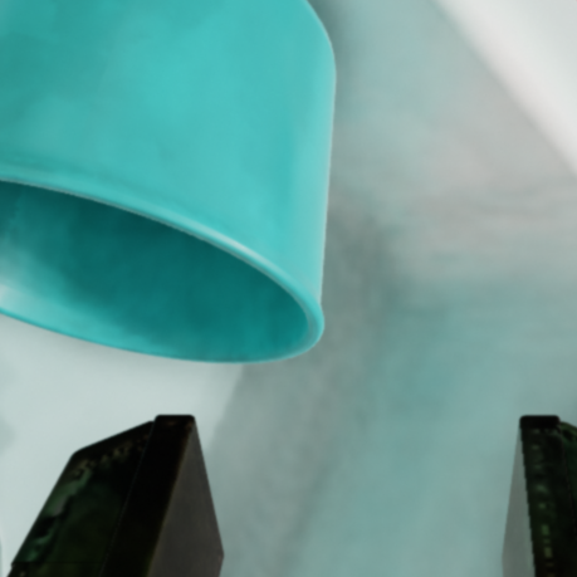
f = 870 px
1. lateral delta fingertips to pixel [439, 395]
Right: 0.013 m
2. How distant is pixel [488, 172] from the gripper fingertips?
Approx. 0.071 m
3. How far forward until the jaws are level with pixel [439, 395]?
Approx. 0.053 m
